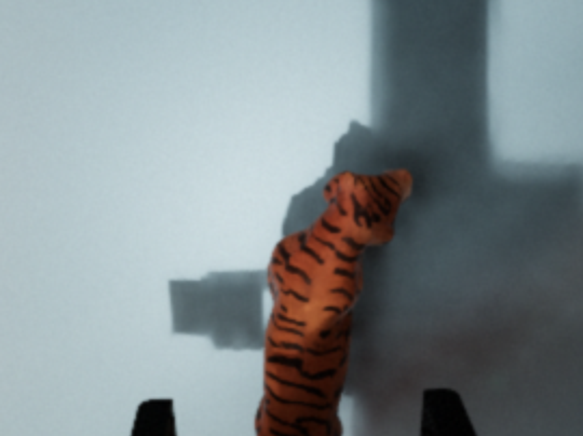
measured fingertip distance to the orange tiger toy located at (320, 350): 2cm
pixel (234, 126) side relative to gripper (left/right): Left
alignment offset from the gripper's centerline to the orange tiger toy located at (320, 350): 1cm right; 1cm up
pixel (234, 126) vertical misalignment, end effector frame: 5cm up
